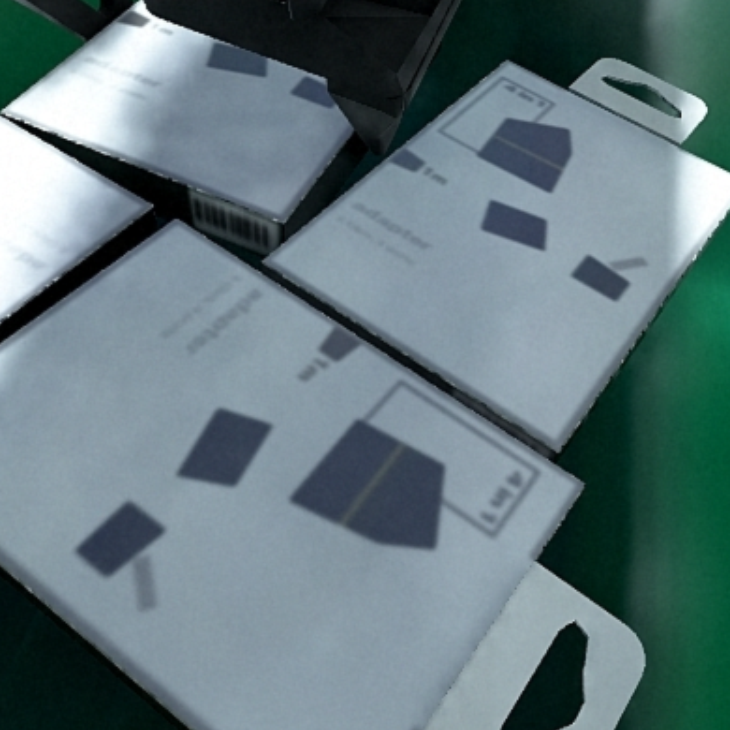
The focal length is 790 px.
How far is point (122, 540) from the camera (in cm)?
16.6
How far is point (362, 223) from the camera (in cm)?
22.8
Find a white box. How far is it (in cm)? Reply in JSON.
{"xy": [302, 521], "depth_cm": 17.4}
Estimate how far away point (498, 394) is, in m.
0.200
